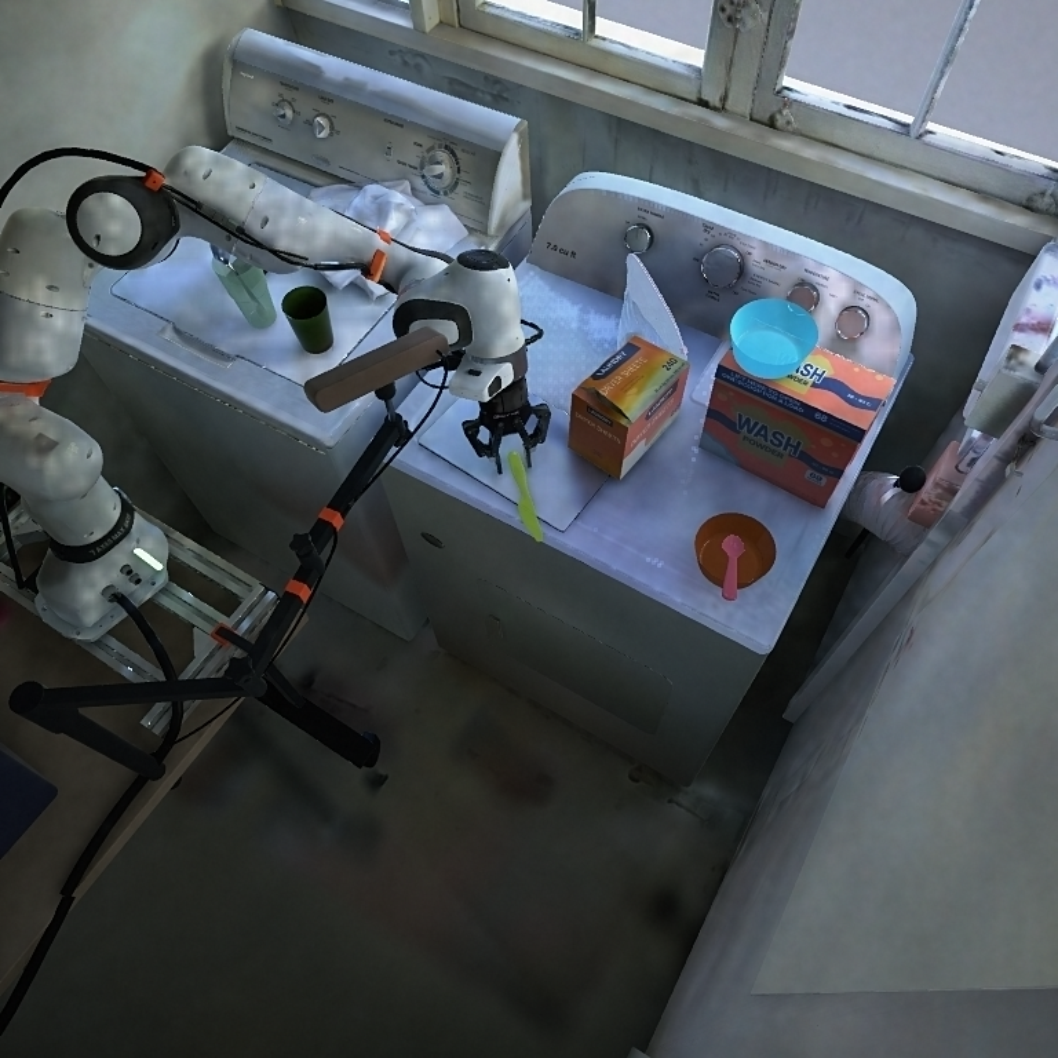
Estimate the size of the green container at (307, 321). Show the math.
Physical size ≈ 11.8 cm
Edge pixels: (296, 288), (327, 350)
Size in pixels = sqrt((327 - 296)^2 + (350 - 288)^2) = 69 px
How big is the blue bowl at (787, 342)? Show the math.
Physical size ≈ 11.8 cm
Edge pixels: (731, 338), (817, 338)
Size in pixels = 817 - 731 = 86 px
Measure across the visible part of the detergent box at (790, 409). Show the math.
Physical size ≈ 22.6 cm
Edge pixels: (715, 371), (860, 445)
Size in pixels = sqrt((860 - 715)^2 + (445 - 371)^2) = 163 px
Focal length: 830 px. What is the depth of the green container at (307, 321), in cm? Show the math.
Depth = focal length * physical size / size in pixels = 830 * 11.8 / 69 = 141.9 cm
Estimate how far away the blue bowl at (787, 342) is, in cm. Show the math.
Depth = focal length * physical size / size in pixels = 830 * 11.8 / 86 = 113.9 cm
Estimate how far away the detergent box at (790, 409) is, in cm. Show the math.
Depth = focal length * physical size / size in pixels = 830 * 22.6 / 163 = 115.1 cm
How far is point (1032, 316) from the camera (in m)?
1.158
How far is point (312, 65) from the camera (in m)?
1.649
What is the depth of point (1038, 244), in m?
1.372
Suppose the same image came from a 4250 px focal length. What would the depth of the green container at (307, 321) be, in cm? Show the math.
Depth = focal length * physical size / size in pixels = 4250 * 11.8 / 69 = 726.8 cm
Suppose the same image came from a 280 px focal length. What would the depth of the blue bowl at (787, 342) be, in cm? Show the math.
Depth = focal length * physical size / size in pixels = 280 * 11.8 / 86 = 38.4 cm
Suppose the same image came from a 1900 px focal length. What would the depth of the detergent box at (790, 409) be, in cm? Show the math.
Depth = focal length * physical size / size in pixels = 1900 * 22.6 / 163 = 263.4 cm
